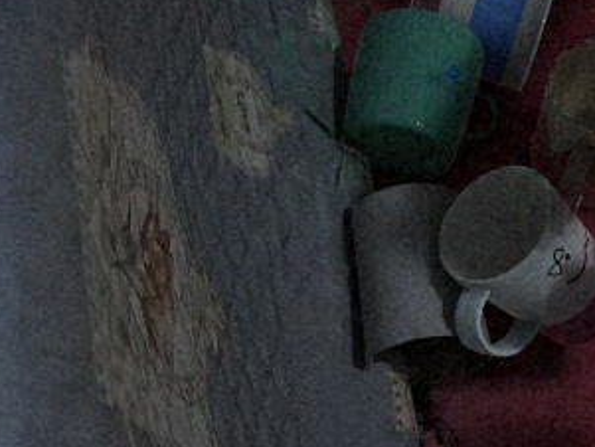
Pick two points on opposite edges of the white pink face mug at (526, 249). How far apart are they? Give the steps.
Physical span ≈ 11.1 cm
Edge pixels: (507, 166), (547, 336)
Apparent span = sqrt((547 - 507)^2 + (336 - 166)^2) = 175 px
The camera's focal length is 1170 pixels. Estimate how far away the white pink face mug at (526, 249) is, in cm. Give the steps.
Distance = focal length * physical span / apparent span = 1170 * 11.1 / 175 = 74.2 cm
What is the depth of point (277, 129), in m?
0.78
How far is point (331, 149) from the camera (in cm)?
79.4
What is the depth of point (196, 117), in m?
0.68
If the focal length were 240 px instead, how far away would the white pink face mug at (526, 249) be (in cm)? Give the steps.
Distance = focal length * physical span / apparent span = 240 * 11.1 / 175 = 15.2 cm
